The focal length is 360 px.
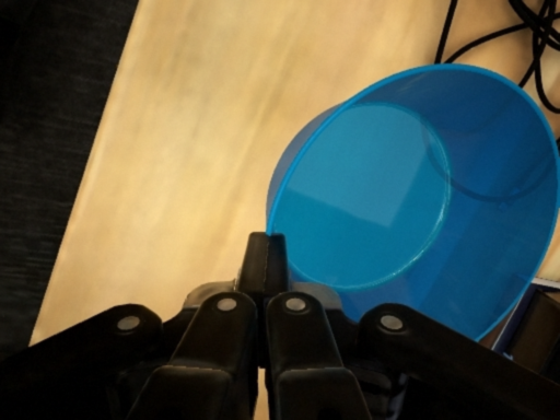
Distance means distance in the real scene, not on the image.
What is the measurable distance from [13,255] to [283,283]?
55.22 inches

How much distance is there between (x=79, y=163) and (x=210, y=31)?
1.082 metres

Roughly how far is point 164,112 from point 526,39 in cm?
26.1

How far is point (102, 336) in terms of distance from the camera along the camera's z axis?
0.065m

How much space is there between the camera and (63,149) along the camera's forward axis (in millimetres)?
1107

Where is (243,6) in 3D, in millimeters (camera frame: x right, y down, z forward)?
(-22, -122, 217)

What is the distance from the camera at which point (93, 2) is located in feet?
3.273

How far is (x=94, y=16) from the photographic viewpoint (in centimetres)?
100.9

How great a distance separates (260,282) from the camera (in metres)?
0.086

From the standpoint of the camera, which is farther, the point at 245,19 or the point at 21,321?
the point at 21,321

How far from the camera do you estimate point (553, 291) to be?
1.069 feet

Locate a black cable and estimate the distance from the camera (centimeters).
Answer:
(548, 30), 23.9 centimeters

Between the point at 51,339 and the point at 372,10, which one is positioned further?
the point at 372,10

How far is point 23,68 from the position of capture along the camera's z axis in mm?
1016

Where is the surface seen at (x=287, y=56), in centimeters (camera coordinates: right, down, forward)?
(0.5, -9.8, 23.2)

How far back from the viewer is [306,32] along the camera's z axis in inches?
9.04

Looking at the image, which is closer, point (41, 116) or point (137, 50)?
point (137, 50)

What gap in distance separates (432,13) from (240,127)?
5.87 inches
